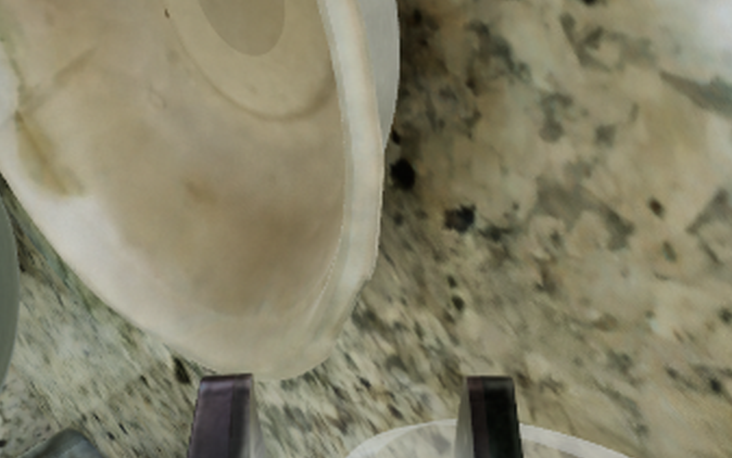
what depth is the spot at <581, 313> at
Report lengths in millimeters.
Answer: 210 mm
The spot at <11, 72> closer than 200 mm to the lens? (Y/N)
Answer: N
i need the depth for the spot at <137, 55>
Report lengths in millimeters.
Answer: 287 mm
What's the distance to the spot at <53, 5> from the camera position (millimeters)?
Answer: 277 mm
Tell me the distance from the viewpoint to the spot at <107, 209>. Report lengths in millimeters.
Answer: 281 mm
